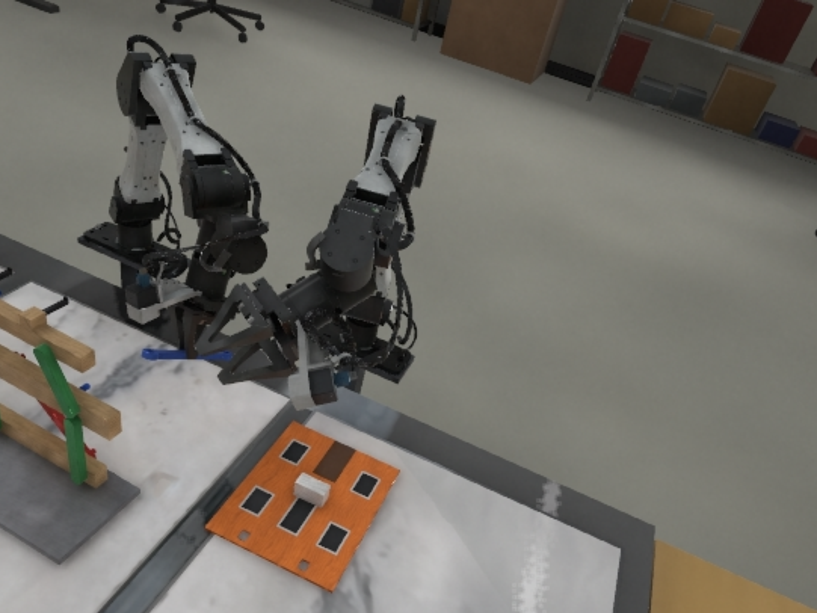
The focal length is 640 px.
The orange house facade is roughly 188 millimeters across.
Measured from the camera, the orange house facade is 903 millimeters away.
